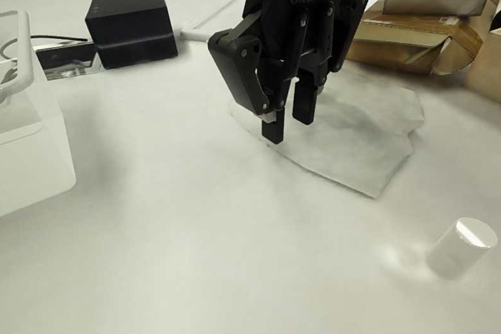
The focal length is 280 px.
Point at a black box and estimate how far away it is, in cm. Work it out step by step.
Position in the image: (132, 32)
Edge pixels: (90, 36), (170, 21)
Size in pixels = √((170 − 90)² + (36 − 21)²) = 81 px
Real size ≈ 11.7 cm
Depth = focal length × real size ÷ size in pixels = 280 × 11.7 ÷ 81 = 40.4 cm
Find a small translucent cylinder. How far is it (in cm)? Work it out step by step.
Position in the image: (457, 250)
Edge pixels: (435, 273), (485, 223)
Size in pixels = √((485 − 435)² + (273 − 223)²) = 71 px
Real size ≈ 4.4 cm
Depth = focal length × real size ÷ size in pixels = 280 × 4.4 ÷ 71 = 17.4 cm
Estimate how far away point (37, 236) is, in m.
0.237
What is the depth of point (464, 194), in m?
0.235
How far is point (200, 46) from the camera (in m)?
0.485
